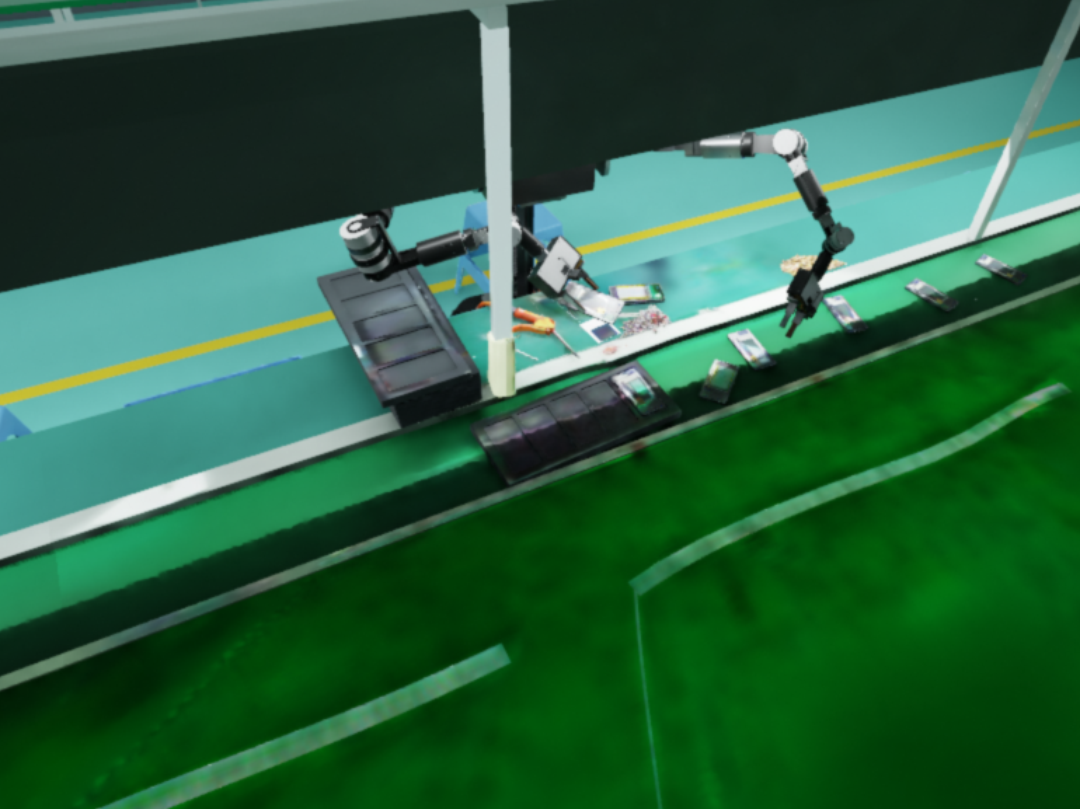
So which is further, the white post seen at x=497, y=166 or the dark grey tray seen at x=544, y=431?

dark grey tray

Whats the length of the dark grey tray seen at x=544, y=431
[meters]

0.53

